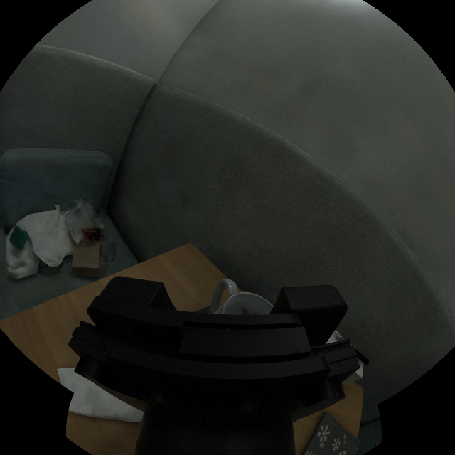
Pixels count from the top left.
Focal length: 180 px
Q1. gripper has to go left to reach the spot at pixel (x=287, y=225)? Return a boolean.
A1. False

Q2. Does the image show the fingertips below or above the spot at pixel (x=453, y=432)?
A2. Above.

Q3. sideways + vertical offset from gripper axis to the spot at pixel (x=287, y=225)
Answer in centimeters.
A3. Right: 13 cm; down: 3 cm.

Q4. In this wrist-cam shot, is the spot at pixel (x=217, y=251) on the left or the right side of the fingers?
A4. Left.

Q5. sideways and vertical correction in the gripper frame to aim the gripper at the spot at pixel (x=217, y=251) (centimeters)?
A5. Left: 4 cm; down: 15 cm.

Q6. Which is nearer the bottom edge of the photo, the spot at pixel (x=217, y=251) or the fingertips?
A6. The fingertips.

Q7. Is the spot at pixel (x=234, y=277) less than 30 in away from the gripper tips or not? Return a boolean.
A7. True

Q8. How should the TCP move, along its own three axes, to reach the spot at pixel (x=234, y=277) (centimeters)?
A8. Right: 1 cm; down: 21 cm; forward: 30 cm.

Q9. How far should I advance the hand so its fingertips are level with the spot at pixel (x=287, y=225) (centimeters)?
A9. 28 cm.

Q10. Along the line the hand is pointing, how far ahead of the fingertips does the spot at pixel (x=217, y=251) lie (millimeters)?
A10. 338 mm.

